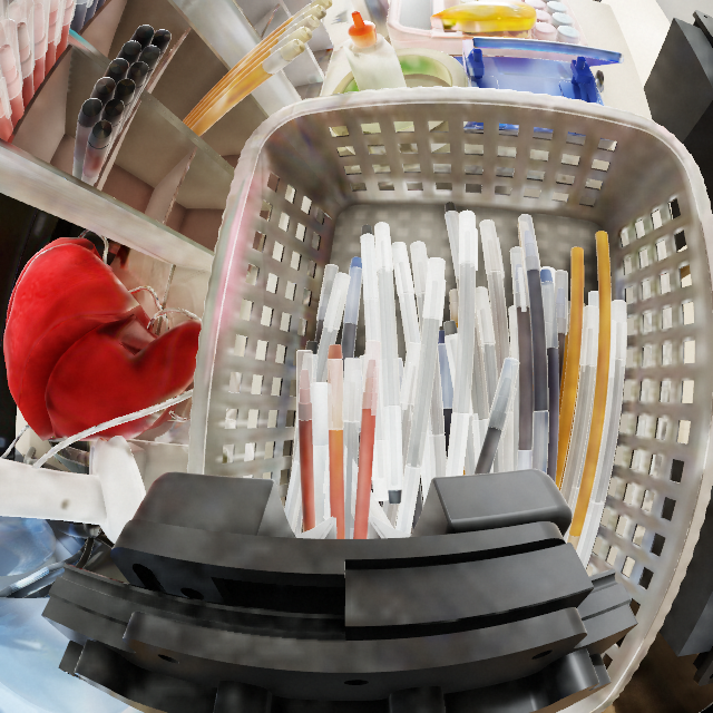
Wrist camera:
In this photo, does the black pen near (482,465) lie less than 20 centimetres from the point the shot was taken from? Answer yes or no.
yes

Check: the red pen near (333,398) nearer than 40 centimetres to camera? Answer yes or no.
yes

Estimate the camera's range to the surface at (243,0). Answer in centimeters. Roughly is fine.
14 centimetres

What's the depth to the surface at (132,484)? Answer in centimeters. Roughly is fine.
14 centimetres

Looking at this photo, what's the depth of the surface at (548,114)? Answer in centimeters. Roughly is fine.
11 centimetres

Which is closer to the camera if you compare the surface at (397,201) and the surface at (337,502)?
the surface at (337,502)

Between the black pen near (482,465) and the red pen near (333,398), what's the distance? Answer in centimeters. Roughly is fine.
7 centimetres

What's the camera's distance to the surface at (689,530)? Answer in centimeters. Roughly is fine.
8 centimetres

